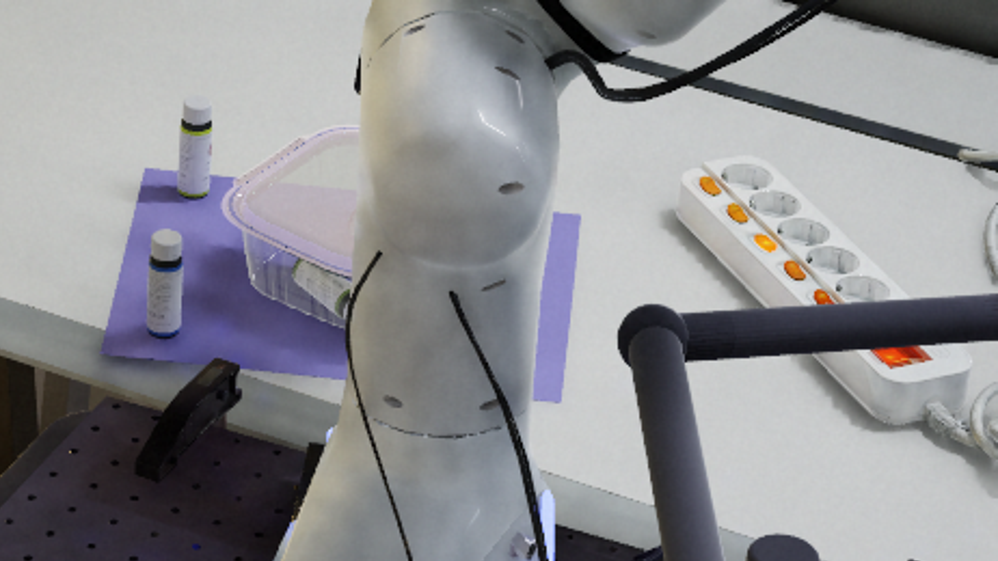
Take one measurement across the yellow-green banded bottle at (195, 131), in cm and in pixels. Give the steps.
Actual size ≈ 8.2 cm
Endpoints: (192, 200), (198, 95)
Size in pixels = sqrt((198 - 192)^2 + (200 - 95)^2) = 105 px
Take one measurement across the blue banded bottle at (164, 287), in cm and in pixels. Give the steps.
Actual size ≈ 8.1 cm
Endpoints: (162, 338), (167, 229)
Size in pixels = sqrt((167 - 162)^2 + (338 - 229)^2) = 109 px
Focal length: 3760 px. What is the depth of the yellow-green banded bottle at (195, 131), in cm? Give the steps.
Depth = focal length * actual size / size in pixels = 3760 * 8.2 / 105 = 293.6 cm
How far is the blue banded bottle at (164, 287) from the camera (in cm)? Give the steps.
Depth = focal length * actual size / size in pixels = 3760 * 8.1 / 109 = 279.4 cm
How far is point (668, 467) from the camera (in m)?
2.000
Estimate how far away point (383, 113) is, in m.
2.031
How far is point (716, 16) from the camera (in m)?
3.107
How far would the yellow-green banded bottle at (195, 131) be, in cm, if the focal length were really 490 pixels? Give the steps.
Depth = focal length * actual size / size in pixels = 490 * 8.2 / 105 = 38.3 cm
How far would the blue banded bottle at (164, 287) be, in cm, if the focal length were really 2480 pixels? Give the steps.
Depth = focal length * actual size / size in pixels = 2480 * 8.1 / 109 = 184.3 cm
